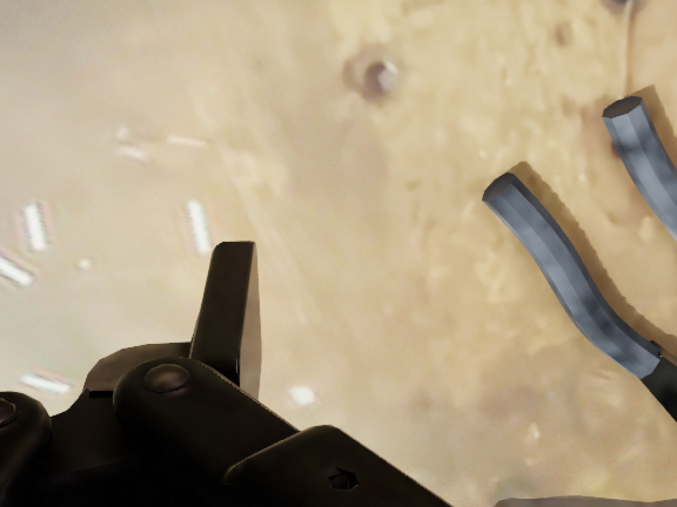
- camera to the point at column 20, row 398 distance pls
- 0.112 m.
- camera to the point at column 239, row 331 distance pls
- 0.129 m.
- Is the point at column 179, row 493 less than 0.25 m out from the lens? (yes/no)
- Yes.
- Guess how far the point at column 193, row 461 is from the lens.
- 0.101 m.
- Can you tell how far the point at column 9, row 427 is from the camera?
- 0.106 m.
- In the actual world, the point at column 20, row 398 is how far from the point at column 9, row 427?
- 0.006 m.
